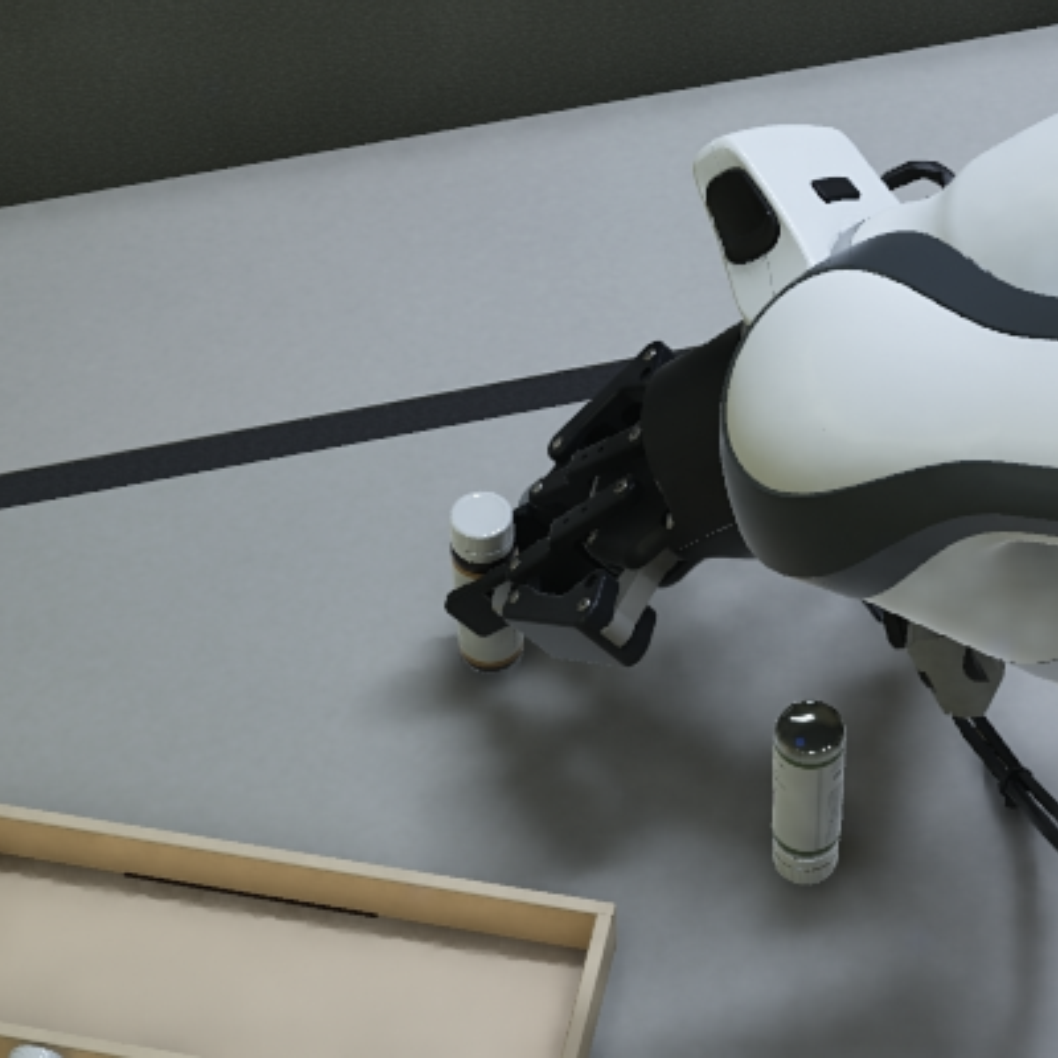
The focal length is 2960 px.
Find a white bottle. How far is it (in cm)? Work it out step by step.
Pixel: (797, 800)
Endpoints: (772, 780), (843, 780)
Apparent size = 843 - 772 = 71 px
True size ~ 2.4 cm
Distance from the camera = focal length * true size / apparent size = 2960 * 2.4 / 71 = 100.1 cm
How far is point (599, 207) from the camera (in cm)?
127.5
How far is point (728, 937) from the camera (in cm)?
103.3
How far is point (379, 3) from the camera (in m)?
1.258
